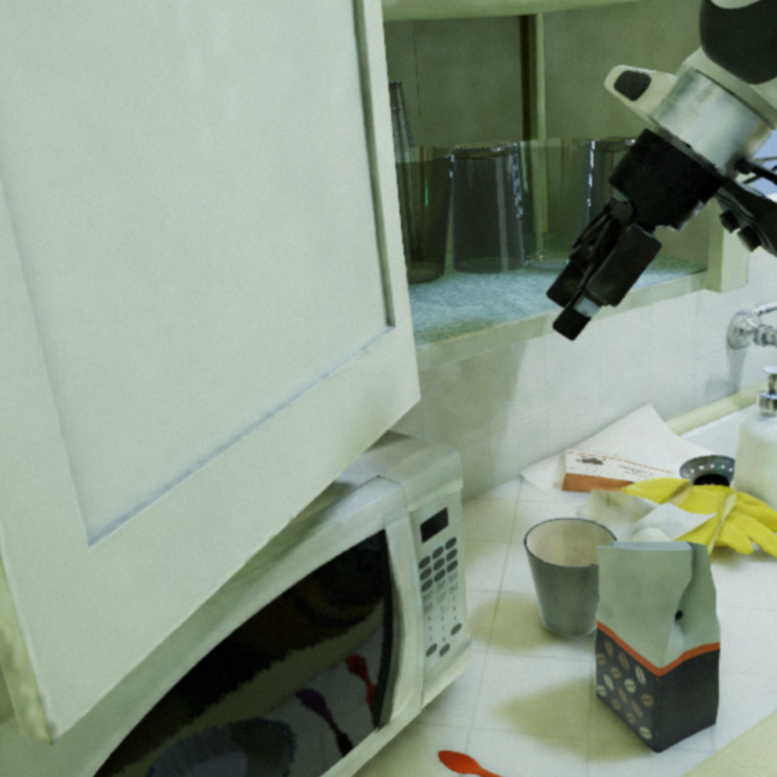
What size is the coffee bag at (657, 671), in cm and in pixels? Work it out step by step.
Actual span ≈ 19.4 cm
Edge pixels: (657, 542), (657, 753)
Apparent span = 753 − 542 = 211 px
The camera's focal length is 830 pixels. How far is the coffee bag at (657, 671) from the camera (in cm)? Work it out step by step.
Depth = focal length × actual span / apparent span = 830 × 19.4 / 211 = 76.3 cm
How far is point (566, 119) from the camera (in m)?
1.078
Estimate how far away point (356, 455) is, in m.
0.581
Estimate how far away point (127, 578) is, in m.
0.383
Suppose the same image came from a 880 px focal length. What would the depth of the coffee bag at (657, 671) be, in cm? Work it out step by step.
Depth = focal length × actual span / apparent span = 880 × 19.4 / 211 = 80.9 cm
